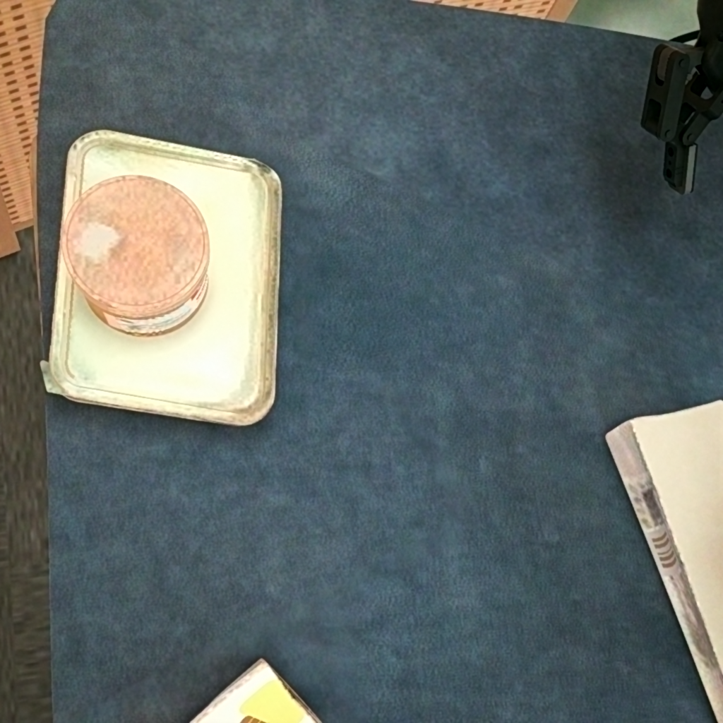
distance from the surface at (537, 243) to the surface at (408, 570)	28.6 cm
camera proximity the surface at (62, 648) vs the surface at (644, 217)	the surface at (62, 648)
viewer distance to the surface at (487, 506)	82.2 cm
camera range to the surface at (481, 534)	81.5 cm
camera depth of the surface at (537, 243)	89.0 cm
